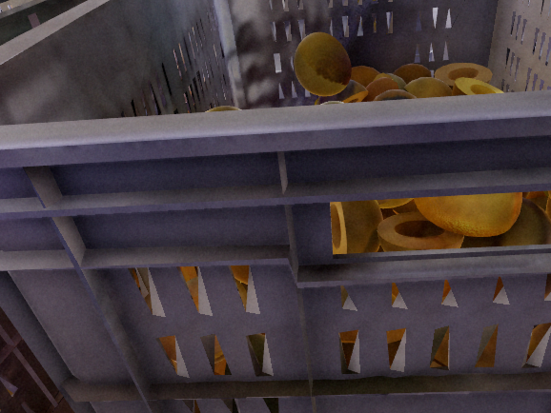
- Compared with pixel (292,44), is the blemished fruit @ (325,52) closer to the camera?
- Yes.
- How far back from the lens is pixel (295,195)?
- About 128 mm.
- Depth reading at pixel (361,304)?
- About 162 mm.
- Which sits further from the lens, pixel (265,63) or pixel (160,323)?
- Pixel (265,63).
- Pixel (139,374) vs pixel (92,250): how much deeper into the scene is the first?
- About 31 mm.
- how far away is the blemished fruit @ (325,52) from pixel (292,44)
- About 269 mm.
